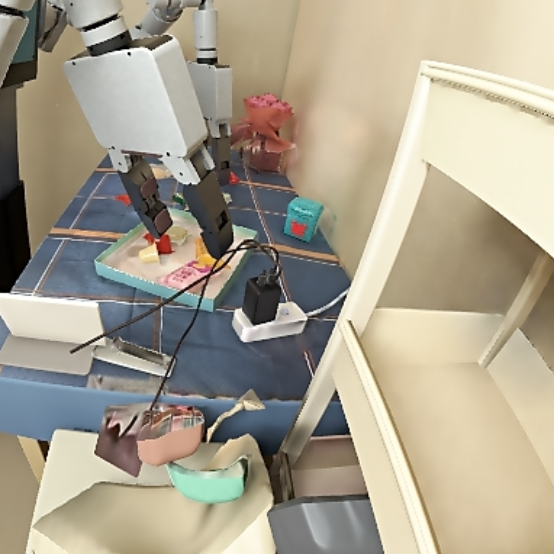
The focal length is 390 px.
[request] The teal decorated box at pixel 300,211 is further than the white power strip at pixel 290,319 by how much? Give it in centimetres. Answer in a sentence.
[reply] The extra depth of the teal decorated box at pixel 300,211 over the white power strip at pixel 290,319 is 28.7 cm.
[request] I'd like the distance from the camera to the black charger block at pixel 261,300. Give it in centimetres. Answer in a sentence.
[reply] Seen from the camera, the black charger block at pixel 261,300 lies at a depth of 57.0 cm.
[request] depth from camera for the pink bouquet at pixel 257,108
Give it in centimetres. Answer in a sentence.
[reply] In this image, the depth of the pink bouquet at pixel 257,108 is roughly 122.8 cm.
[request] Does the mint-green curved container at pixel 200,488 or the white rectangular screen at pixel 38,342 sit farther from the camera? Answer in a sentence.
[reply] Comparing the mint-green curved container at pixel 200,488 with the white rectangular screen at pixel 38,342, the object at greater depth is the white rectangular screen.
